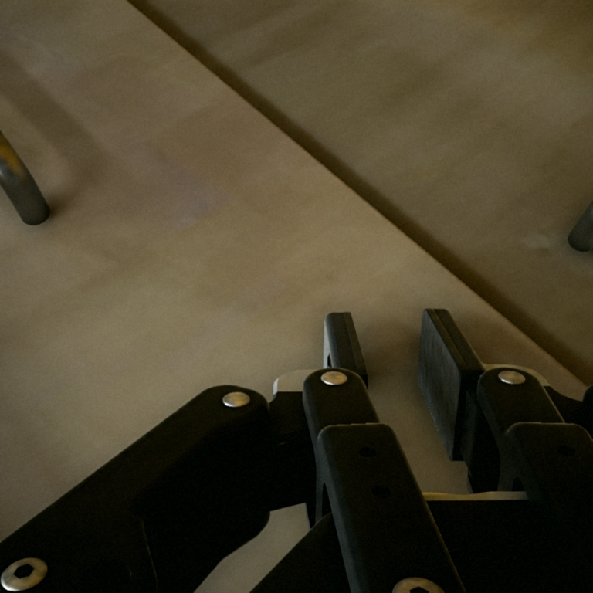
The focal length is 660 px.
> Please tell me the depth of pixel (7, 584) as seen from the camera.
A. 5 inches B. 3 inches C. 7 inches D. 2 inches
B. 3 inches
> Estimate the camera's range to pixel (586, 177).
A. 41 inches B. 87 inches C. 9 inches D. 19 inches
C. 9 inches
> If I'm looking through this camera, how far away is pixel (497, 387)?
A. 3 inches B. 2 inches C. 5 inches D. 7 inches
C. 5 inches
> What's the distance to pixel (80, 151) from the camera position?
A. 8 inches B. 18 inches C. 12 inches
A. 8 inches
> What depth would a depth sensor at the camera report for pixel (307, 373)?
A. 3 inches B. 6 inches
B. 6 inches
